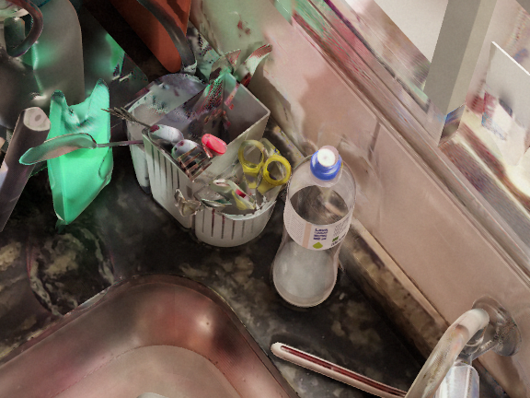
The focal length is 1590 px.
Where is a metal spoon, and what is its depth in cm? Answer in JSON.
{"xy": [56, 145], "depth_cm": 140.3}
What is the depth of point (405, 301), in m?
1.43
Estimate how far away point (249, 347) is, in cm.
149.4
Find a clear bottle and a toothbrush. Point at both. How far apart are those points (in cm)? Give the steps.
Clear bottle: pixel (318, 245), depth ≈ 136.9 cm
Toothbrush: pixel (383, 392), depth ≈ 143.2 cm
Offset across the image ≈ 14.9 cm
Depth offset = 143.2 - 136.9 = 6.3 cm
Distance = √(offset across the image² + depth offset²) = √(14.9² + 6.3²) = 16.2 cm
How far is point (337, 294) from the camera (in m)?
1.49
